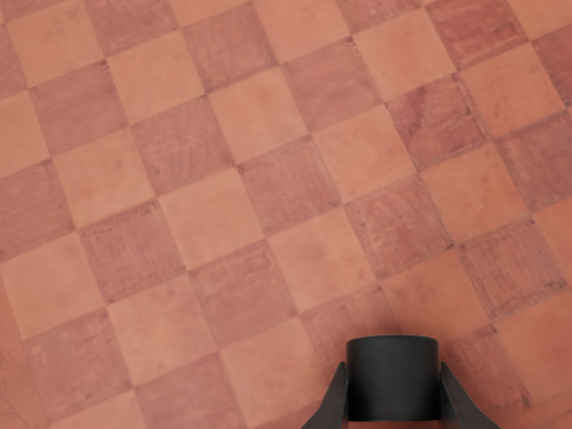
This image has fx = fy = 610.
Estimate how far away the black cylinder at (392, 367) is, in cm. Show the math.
True span ≈ 2.4 cm
Endpoints: (392, 335), (394, 421)
Span in the image = √((394 − 392)² + (421 − 335)²) = 86 px
Depth = focal length × true span / span in the image = 610 × 2.4 / 86 = 17.0 cm
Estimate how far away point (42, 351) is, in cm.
20.5
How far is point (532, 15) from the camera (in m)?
0.23
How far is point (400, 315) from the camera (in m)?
0.21
